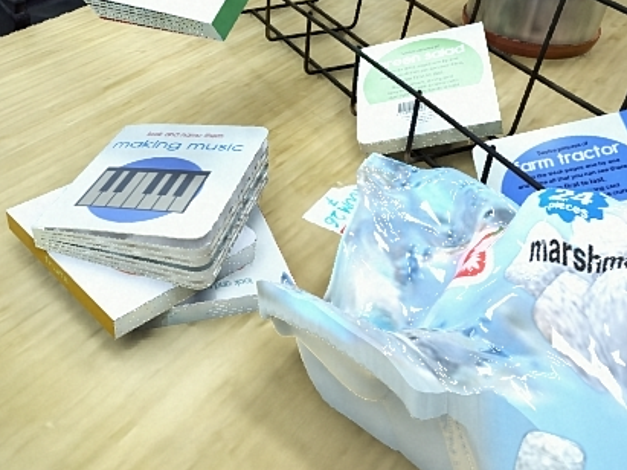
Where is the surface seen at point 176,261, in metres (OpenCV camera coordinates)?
(-0.061, 0.012, 0.312)

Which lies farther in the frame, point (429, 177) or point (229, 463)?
point (429, 177)

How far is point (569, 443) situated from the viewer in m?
0.230

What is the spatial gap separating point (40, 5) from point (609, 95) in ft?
1.719

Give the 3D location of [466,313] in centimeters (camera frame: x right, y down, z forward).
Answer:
(5.5, 2.8, 27.0)

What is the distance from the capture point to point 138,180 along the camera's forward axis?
344mm

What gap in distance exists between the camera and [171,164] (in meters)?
0.355

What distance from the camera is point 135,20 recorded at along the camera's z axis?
0.318 metres

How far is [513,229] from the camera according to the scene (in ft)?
0.941

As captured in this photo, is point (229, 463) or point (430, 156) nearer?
point (229, 463)

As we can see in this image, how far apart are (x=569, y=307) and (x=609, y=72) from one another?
0.416 m

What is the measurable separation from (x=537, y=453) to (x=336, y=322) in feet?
0.240

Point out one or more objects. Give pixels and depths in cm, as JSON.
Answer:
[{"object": "white book", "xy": [165, 209], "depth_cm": 32.1}]

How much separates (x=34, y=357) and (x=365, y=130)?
0.257 m

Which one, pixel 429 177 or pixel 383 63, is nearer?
pixel 429 177

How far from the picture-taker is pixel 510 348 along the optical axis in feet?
0.823

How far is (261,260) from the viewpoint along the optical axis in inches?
14.34

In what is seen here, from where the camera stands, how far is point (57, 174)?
423 millimetres
